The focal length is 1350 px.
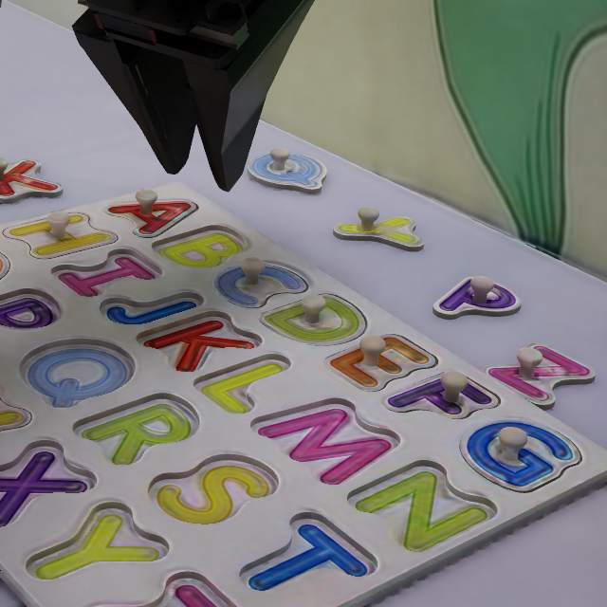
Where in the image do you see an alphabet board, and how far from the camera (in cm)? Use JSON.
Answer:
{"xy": [134, 493], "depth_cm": 47.8}

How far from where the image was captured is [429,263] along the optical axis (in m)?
0.670

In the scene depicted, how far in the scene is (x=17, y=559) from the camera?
1.453ft

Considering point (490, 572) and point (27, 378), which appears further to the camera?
point (27, 378)

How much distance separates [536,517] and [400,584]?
6.8 cm

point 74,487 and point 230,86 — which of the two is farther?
point 230,86

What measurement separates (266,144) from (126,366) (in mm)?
265

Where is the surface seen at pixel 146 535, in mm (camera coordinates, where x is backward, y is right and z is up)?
(-461, -54, -79)

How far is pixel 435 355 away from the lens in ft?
1.900

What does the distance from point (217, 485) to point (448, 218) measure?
0.902ft

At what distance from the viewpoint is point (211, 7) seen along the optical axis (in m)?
0.504

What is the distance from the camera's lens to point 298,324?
0.592 m

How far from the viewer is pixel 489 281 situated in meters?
0.627

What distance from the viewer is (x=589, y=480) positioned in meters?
0.509

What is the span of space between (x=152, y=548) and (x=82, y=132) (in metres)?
0.380

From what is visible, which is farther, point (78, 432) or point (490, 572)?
point (78, 432)

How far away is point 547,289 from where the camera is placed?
656mm

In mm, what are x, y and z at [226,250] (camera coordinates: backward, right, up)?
(-656, -38, 26)
